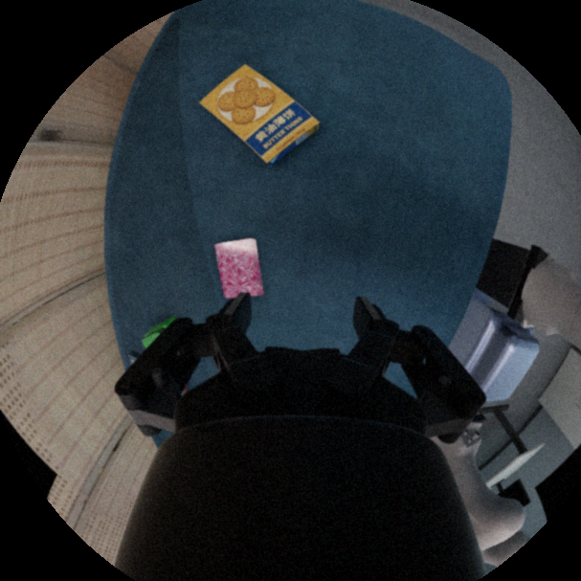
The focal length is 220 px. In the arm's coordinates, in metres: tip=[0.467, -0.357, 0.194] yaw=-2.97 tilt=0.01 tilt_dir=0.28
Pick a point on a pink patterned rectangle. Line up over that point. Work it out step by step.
Pink patterned rectangle: at (229, 264)
Spot straight below the gripper: (304, 256)
Offset right in the picture ≈ -0.110 m
Offset up in the picture ≈ -0.012 m
Picture right, in the arm's axes = (cos(yaw), sin(yaw)) = (cos(-2.97), sin(-2.97)) = (-0.985, -0.171)
Picture up, in the arm's axes = (-sin(yaw), cos(yaw)) = (0.171, -0.985)
Move = offset right · picture right + offset up · picture up = -0.110 · (-0.985, -0.171) + (-0.012) · (0.171, -0.985) = (0.106, 0.031) m
New position = tip + move = (0.467, -0.357) + (0.106, 0.031) = (0.573, -0.326) m
Distance to move = √(0.106² + 0.031²) = 0.110 m
Already lined up (within 0.02 m)? 0.110 ≥ 0.02, so no
